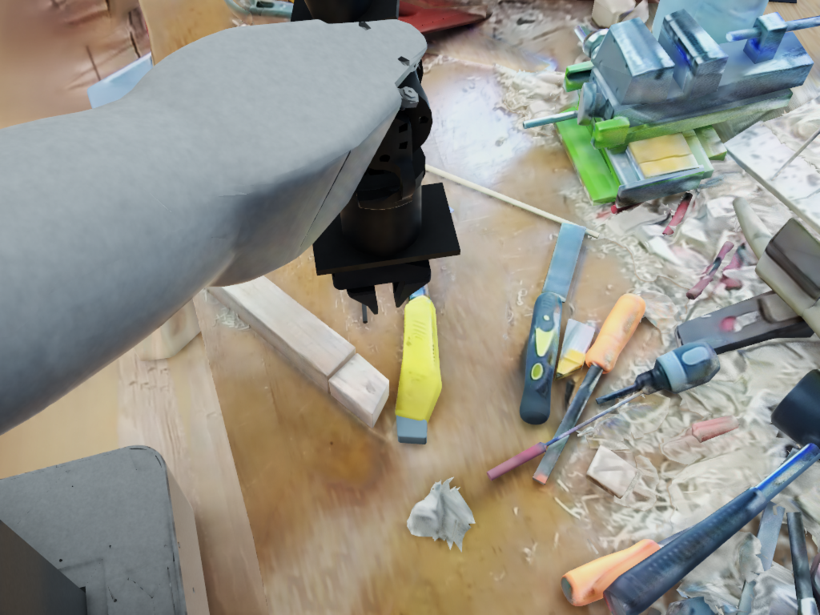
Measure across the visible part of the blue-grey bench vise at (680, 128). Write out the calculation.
Actual size ≈ 17.2 cm
Opposite edges: (663, 19), (690, 189)
Apparent size = sqrt((690 - 663)^2 + (189 - 19)^2) = 172 px
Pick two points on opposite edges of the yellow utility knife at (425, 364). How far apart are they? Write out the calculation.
Actual size ≈ 3.3 cm
Opposite edges: (402, 362), (439, 366)
Apparent size = sqrt((439 - 402)^2 + (366 - 362)^2) = 37 px
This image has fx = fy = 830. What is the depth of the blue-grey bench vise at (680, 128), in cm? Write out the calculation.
Depth = focal length * actual size / apparent size = 830 * 17.2 / 172 = 83.0 cm
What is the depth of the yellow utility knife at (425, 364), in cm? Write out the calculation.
Depth = focal length * actual size / apparent size = 830 * 3.3 / 37 = 74.0 cm
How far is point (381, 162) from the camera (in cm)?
49.0
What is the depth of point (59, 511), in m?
1.162
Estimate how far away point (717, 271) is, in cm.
78.1
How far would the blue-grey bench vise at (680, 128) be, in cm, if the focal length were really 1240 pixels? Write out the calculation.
Depth = focal length * actual size / apparent size = 1240 * 17.2 / 172 = 124.0 cm
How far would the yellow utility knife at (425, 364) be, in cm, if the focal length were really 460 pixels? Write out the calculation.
Depth = focal length * actual size / apparent size = 460 * 3.3 / 37 = 41.0 cm
